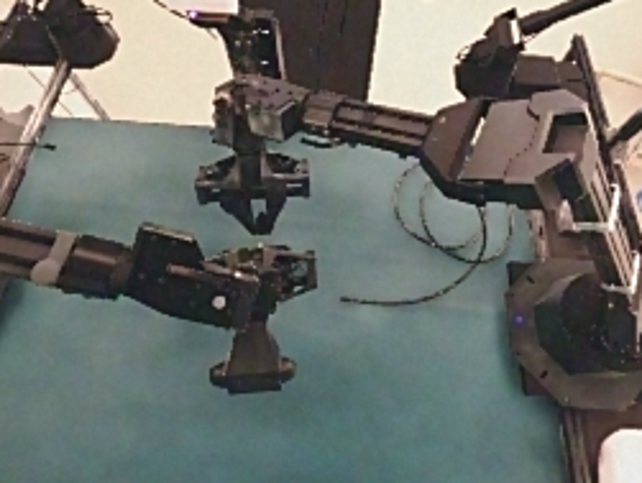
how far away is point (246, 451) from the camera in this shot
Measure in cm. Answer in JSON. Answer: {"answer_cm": 60}
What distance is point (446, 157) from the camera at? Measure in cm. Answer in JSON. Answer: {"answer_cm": 35}
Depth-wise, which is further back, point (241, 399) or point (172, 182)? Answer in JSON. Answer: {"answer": "point (172, 182)"}
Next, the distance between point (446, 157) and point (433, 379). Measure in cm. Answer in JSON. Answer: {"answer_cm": 38}
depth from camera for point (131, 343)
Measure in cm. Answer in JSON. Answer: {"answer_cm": 65}
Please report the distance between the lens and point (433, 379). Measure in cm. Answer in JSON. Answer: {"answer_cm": 62}
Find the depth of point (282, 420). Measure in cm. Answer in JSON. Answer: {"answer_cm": 61}
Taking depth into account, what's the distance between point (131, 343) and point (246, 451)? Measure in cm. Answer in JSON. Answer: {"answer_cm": 22}
